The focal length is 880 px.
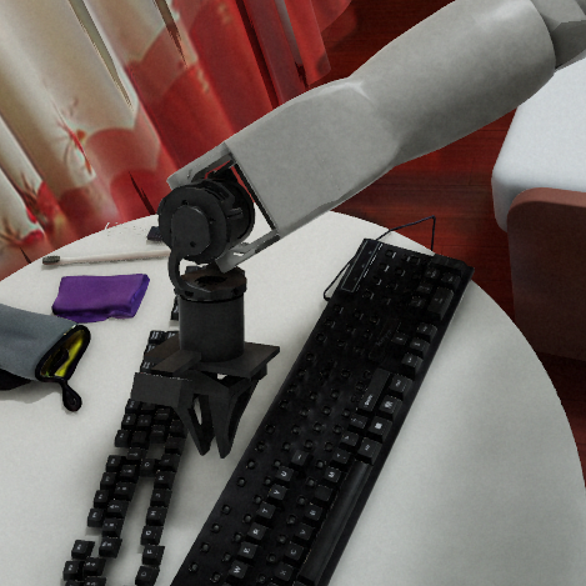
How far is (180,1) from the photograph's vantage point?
5.377ft

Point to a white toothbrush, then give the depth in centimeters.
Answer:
(121,256), 104.6 centimeters

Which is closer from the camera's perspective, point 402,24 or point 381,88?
point 381,88

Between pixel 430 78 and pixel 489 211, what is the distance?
1275mm

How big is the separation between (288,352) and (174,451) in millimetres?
153

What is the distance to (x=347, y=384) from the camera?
2.792ft

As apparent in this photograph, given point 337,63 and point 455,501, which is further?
point 337,63

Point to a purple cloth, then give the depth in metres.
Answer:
(106, 291), 1.011 metres

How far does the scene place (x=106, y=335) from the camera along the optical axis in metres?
0.985

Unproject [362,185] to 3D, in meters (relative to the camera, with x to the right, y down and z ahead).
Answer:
(0.057, -0.087, 0.712)

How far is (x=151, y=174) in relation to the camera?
155.7cm

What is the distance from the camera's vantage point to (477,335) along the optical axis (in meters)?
0.863

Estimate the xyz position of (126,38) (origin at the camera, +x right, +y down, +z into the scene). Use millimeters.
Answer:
(-294, -452, 1575)

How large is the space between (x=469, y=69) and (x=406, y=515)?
0.384m

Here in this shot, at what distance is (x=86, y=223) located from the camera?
144.2 centimetres

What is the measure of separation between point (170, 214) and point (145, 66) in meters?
0.986

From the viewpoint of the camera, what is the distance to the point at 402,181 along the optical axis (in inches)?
81.10

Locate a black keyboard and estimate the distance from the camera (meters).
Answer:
[330,380], 0.857 meters

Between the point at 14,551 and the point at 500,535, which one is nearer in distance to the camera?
the point at 500,535

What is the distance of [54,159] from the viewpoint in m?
1.349
